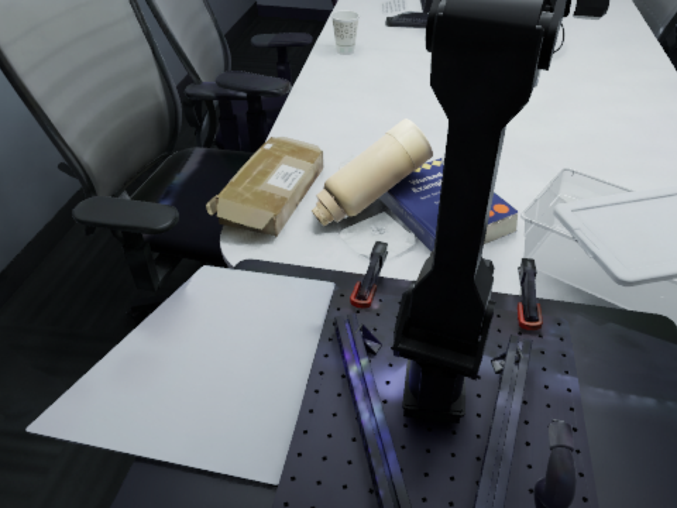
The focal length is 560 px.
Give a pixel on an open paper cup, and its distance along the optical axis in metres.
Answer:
(346, 30), 1.715 metres

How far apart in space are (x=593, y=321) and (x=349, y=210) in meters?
0.504

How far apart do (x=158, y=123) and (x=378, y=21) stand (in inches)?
34.48

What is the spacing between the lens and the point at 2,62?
118.2 centimetres

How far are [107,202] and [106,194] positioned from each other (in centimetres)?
26.2

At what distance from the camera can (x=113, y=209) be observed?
1.294 m

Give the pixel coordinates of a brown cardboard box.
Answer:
(268, 209)

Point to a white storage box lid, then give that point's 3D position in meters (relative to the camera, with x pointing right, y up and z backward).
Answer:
[657,240], at (0.507, 0.021, -0.859)

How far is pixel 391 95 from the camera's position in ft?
5.088

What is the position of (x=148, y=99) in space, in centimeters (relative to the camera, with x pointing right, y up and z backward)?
(-53.8, 43.9, -163.0)

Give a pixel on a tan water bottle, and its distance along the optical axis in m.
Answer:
(388, 162), 1.055 m

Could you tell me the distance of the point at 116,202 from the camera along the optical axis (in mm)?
1315

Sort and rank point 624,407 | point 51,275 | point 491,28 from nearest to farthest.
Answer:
point 491,28
point 624,407
point 51,275

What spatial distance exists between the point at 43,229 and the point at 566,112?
6.136ft

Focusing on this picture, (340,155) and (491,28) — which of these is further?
(340,155)

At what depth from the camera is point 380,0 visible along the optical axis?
2.204 metres

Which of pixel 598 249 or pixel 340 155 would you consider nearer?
pixel 598 249

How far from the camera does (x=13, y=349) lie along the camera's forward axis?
6.079 feet

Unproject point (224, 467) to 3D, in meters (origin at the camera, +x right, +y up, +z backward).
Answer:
(-0.112, -0.211, -0.561)

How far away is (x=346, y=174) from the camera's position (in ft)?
3.483

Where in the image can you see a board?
(240, 342)

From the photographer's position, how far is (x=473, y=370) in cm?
51.1
